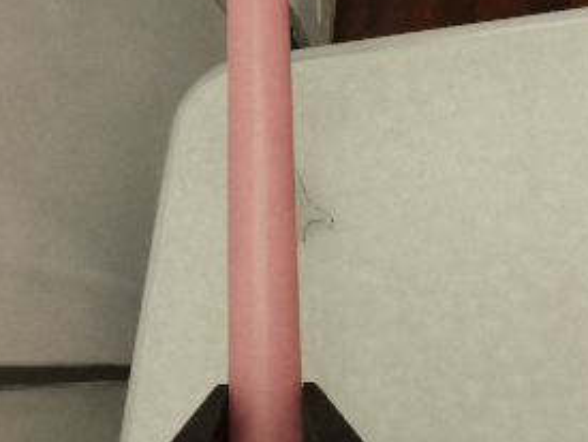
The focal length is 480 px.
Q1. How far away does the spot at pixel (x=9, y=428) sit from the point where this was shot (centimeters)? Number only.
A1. 35.0

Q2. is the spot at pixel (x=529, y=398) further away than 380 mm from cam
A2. no

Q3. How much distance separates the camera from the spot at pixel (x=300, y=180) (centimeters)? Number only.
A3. 29.6

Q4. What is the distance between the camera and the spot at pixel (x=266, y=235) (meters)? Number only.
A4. 0.108

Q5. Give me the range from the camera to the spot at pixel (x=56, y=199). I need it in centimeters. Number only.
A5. 36.2

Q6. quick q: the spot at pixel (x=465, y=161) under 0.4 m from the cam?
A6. yes

